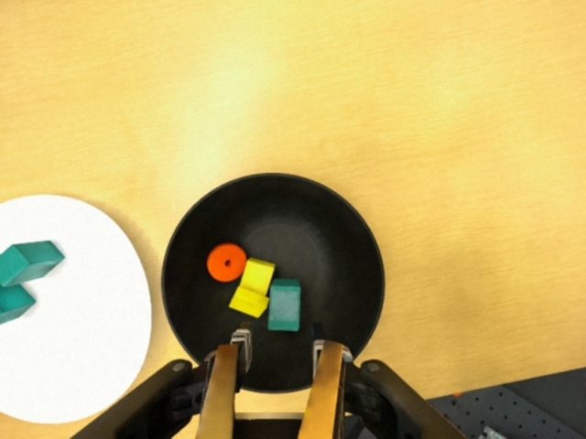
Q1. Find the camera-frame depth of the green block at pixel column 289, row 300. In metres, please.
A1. The depth is 0.190 metres.

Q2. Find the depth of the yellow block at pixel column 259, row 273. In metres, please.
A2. The depth is 0.214 metres.

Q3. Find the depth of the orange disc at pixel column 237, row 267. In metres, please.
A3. The depth is 0.217 metres.

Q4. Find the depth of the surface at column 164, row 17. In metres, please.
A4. The depth is 0.227 metres.

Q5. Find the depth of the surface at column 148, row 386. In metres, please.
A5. The depth is 0.093 metres.

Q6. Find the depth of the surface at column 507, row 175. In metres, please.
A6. The depth is 0.232 metres.

